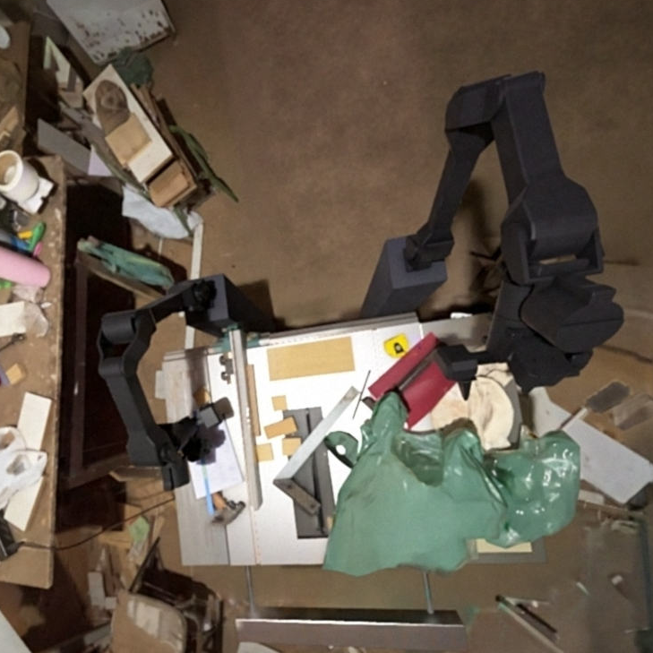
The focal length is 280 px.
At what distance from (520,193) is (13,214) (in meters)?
1.426

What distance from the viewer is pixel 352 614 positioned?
0.673 m

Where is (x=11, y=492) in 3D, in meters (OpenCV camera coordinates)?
(-1.028, 0.533, 0.688)

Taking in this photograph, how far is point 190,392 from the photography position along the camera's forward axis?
78.3 centimetres

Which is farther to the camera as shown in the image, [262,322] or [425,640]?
[262,322]

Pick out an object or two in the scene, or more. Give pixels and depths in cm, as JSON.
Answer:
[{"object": "green plastic bag", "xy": [391, 475], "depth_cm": 53.8}, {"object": "flat metal strip", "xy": [286, 485], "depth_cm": 70.0}, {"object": "white board", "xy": [42, 412], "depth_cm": 77.6}, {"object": "metal rip fence", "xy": [238, 334], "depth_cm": 76.7}]

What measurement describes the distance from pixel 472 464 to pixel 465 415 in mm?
181

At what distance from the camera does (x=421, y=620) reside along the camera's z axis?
2.167 feet

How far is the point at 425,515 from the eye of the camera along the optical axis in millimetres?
492

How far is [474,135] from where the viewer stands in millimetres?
525

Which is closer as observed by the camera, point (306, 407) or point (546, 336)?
point (546, 336)

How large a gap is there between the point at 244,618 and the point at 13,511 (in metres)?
0.854

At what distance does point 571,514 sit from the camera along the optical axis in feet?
1.980

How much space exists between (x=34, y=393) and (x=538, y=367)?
1347 mm

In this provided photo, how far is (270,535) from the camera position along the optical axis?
2.286 ft

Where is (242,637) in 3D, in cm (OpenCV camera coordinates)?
(-23.5, 88.2, 63.2)

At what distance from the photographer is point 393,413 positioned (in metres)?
0.628

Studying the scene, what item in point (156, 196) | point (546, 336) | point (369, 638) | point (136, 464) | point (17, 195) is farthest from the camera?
point (156, 196)
